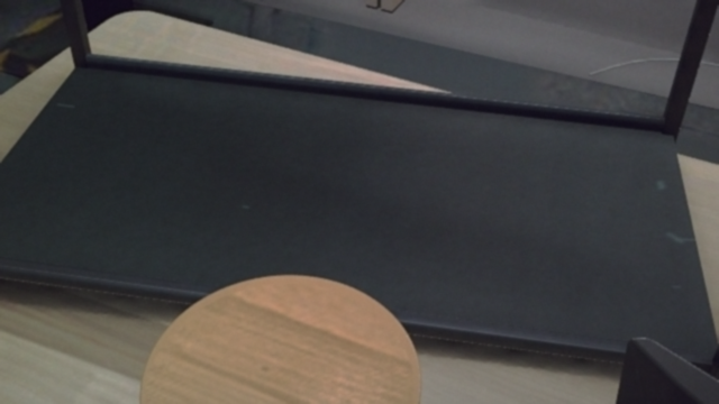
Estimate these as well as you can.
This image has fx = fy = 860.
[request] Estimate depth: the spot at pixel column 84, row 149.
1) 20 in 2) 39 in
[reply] 1
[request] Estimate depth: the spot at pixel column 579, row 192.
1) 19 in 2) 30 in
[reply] 1
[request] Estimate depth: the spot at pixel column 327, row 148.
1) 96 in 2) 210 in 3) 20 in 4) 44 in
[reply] 3
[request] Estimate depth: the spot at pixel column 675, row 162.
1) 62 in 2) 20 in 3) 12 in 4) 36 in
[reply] 2
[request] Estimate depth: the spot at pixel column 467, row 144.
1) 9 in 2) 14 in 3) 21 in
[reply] 3
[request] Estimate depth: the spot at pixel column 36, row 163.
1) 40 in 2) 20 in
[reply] 2
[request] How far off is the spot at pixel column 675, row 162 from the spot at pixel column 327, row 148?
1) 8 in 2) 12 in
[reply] 1
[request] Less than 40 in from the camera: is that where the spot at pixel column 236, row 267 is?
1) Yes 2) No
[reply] 1
